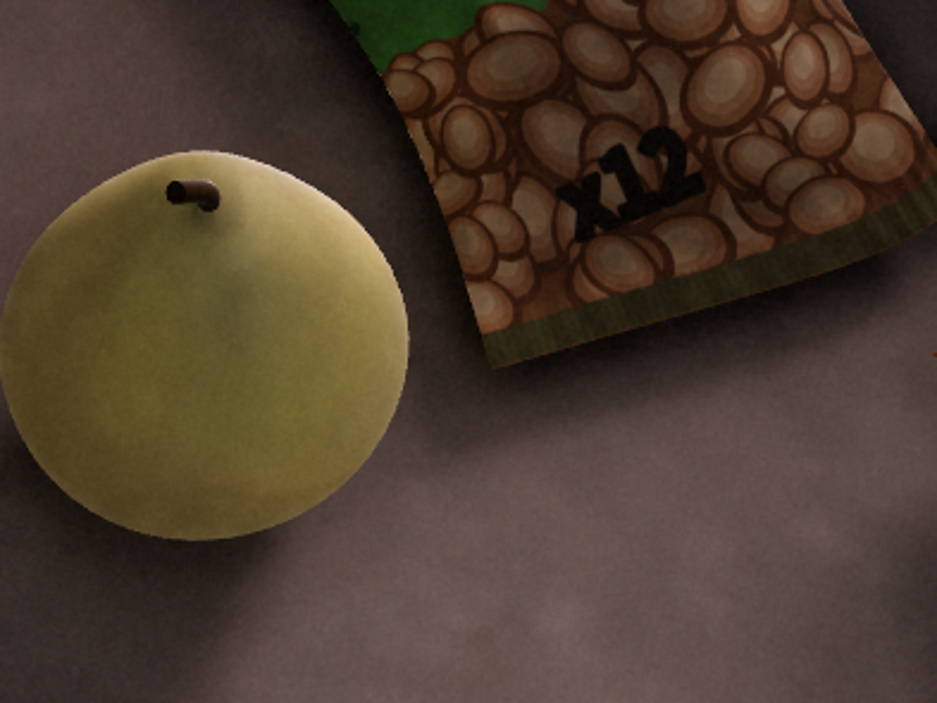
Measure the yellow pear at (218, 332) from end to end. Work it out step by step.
Physical span ≈ 7.2 cm
Edge pixels: (62, 489), (343, 208)
Span in pixels = √((343 − 62)² + (489 − 208)²) = 397 px
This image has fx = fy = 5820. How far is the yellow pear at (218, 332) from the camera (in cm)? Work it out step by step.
Depth = focal length × physical span ÷ span in pixels = 5820 × 7.2 ÷ 397 = 105.6 cm
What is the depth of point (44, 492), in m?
1.082
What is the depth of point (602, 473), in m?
1.092
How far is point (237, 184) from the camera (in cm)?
102.9
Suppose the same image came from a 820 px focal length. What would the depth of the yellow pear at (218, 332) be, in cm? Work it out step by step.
Depth = focal length × physical span ÷ span in pixels = 820 × 7.2 ÷ 397 = 14.9 cm
